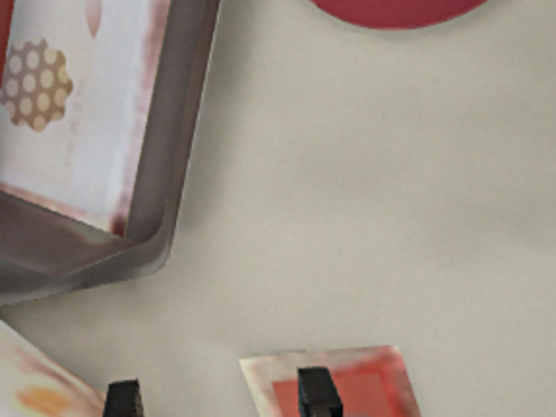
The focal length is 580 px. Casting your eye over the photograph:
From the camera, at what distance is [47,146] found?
0.755 ft

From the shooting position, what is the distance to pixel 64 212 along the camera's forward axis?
233mm

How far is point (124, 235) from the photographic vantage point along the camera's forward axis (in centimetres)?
23.0

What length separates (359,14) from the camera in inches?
7.76

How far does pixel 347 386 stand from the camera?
0.22 m

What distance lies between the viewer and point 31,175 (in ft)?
0.77

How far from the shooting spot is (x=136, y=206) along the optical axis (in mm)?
227
